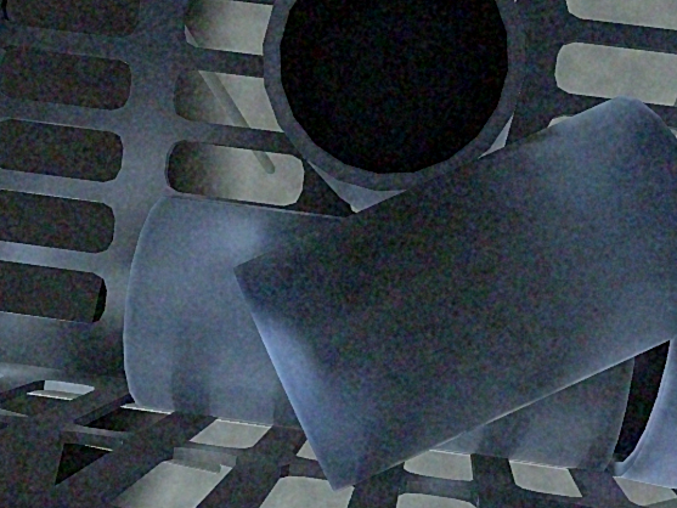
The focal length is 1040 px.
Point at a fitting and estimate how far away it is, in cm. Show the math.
Position in the image: (353, 327)
Edges: (443, 173), (543, 397)
Span in pixels = √((543 − 443)² + (397 − 173)²) = 245 px
True span ≈ 3.6 cm
Distance = focal length × true span / span in pixels = 1040 × 3.6 / 245 = 15.3 cm
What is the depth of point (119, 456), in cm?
15.9
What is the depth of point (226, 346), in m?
0.18
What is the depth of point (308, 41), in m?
0.18
